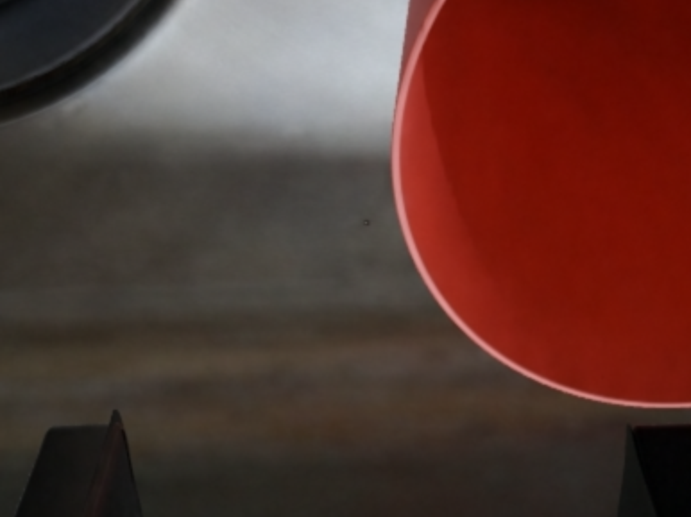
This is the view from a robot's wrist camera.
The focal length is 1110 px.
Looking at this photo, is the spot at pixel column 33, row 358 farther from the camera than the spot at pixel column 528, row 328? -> yes
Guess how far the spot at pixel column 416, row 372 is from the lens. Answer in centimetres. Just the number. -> 34.1
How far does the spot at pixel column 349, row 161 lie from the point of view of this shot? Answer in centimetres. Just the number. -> 31.6
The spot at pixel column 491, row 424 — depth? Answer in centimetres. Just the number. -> 33.6
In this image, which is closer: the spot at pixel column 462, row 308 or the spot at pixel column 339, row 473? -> spot at pixel column 462, row 308
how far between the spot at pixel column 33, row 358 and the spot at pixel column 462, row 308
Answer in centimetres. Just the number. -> 20.6
